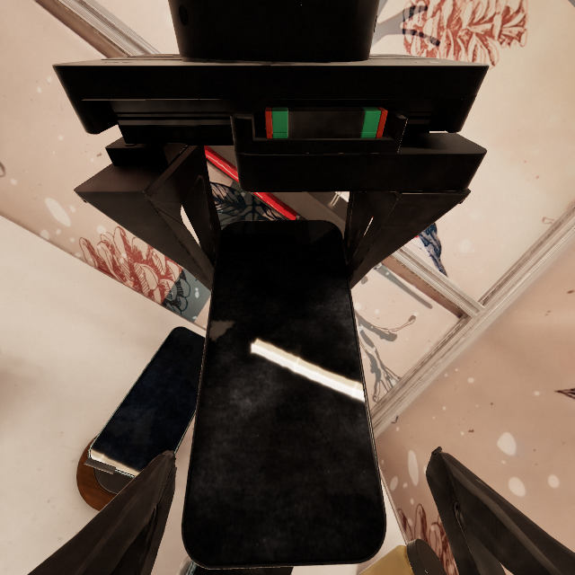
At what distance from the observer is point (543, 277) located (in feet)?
1.730

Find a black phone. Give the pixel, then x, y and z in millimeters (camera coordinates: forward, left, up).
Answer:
(255, 446), at (93, 12, -61)

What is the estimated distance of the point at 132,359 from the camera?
38.4 cm

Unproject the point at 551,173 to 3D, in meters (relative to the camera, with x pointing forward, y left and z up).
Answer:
(0.527, -0.576, 0.248)

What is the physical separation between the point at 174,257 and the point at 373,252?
0.279 feet

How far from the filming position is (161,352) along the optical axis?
10.99 inches

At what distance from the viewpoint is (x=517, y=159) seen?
1.714 feet

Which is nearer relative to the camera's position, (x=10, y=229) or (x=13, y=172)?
(x=10, y=229)

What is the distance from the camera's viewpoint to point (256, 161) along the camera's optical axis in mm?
65

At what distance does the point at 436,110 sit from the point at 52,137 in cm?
70.5

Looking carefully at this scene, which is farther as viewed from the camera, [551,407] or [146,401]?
[551,407]

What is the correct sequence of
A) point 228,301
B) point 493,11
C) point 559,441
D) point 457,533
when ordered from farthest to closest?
point 493,11, point 559,441, point 228,301, point 457,533

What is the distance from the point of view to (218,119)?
6.5 centimetres

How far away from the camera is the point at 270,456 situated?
9.1cm

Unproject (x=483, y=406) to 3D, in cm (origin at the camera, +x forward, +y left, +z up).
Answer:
(48.3, -39.3, -23.8)

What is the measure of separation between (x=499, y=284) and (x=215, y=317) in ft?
2.340

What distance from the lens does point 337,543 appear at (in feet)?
0.265

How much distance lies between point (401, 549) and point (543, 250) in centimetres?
63.4
